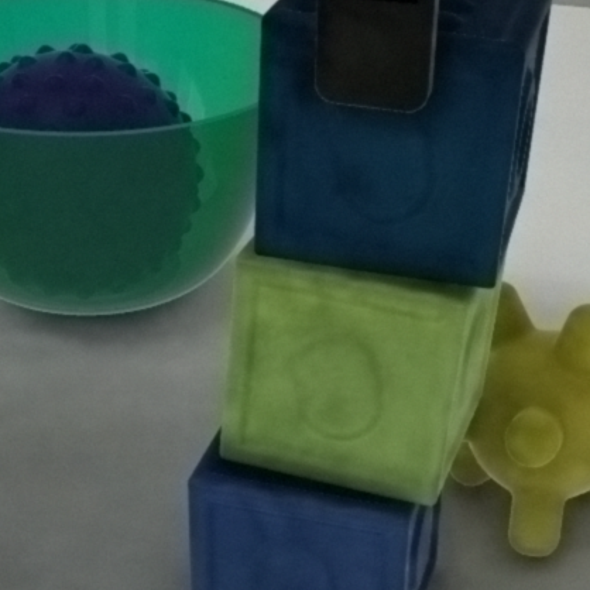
How far is the yellow microbe shaped toy near <556, 395> from me, looking through this camera in cm? Tell me briefly.
Roughly 39.2 centimetres.
If I'm looking through this camera, how far away is the spot at <572, 261> in cm? Answer in a sentence.
Its depth is about 57.4 centimetres.
Now find how far the spot at <380, 167> is from the yellow microbe shaped toy near <556, 395>. (in cm) Tell me briefly.
Looks like 11.2 centimetres.
Relative to the camera, is the spot at <219, 585> nearer than the spot at <583, 6>?
yep
Between the spot at <572, 261> and the light green block near <345, 380>, how far is it in cm? Tell me briefly.
About 26.5 centimetres, straight-line.
camera to the light green block near <345, 380> distance pls
(in cm) Answer in a sentence.
I'd say 33.0 centimetres.
Which object, the spot at <380, 167> or the spot at <524, 548>, has more distance to the camera? Answer in a sentence.
It would be the spot at <524, 548>.
